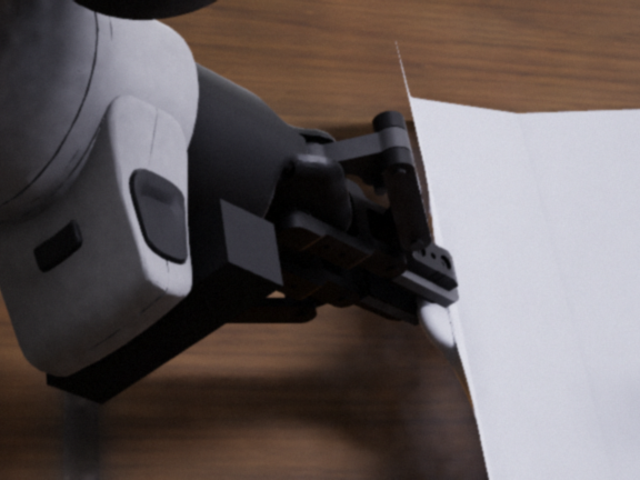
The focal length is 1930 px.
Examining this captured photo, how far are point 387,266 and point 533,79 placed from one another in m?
0.229

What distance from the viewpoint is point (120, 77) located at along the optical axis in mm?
630

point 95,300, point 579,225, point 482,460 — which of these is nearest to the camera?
point 95,300

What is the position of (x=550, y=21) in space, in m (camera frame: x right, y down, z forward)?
(0.116, -0.110, 0.972)

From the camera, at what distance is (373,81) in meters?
0.936

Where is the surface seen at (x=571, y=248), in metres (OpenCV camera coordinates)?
(0.116, 0.004, 0.890)

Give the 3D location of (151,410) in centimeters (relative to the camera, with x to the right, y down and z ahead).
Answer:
(-7.1, 7.2, 81.8)

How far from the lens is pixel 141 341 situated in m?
0.649

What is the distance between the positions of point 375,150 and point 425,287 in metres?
0.087

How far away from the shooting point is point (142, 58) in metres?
0.640

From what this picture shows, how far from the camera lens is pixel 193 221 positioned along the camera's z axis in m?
0.636

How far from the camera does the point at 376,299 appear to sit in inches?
30.44

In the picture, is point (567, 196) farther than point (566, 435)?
Yes

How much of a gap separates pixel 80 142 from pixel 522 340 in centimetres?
29.1

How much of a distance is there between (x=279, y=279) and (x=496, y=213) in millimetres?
273

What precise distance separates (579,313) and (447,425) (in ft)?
0.284

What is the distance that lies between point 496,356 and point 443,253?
0.079 m

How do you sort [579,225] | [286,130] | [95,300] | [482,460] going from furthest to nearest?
[579,225], [482,460], [286,130], [95,300]

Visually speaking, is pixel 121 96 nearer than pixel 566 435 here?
Yes

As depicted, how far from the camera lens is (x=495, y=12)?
971 mm

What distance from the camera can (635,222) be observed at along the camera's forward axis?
0.902 metres

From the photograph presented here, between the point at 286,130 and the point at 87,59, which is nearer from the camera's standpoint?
the point at 87,59

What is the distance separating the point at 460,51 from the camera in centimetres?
95.3
